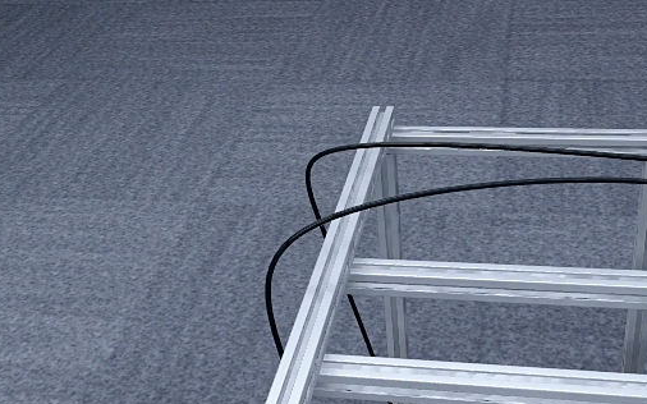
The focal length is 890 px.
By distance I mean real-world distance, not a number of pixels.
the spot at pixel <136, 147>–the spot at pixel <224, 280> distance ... 2ft
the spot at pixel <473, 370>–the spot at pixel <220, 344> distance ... 3ft
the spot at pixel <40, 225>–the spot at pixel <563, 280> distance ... 5ft
